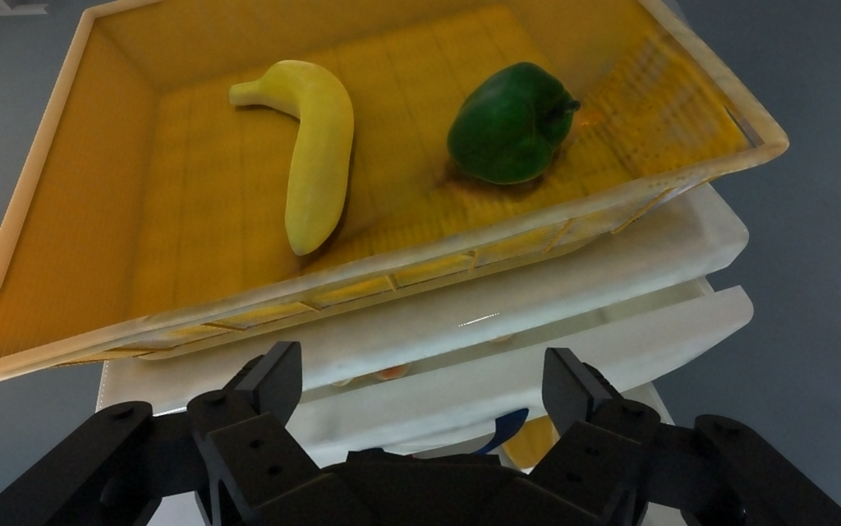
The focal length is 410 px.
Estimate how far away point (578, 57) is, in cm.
30.8
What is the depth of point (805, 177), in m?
1.511
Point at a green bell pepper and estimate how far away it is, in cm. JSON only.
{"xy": [504, 122], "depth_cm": 21.4}
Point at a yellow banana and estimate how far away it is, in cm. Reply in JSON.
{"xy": [310, 223], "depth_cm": 24.0}
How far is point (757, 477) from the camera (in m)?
0.077
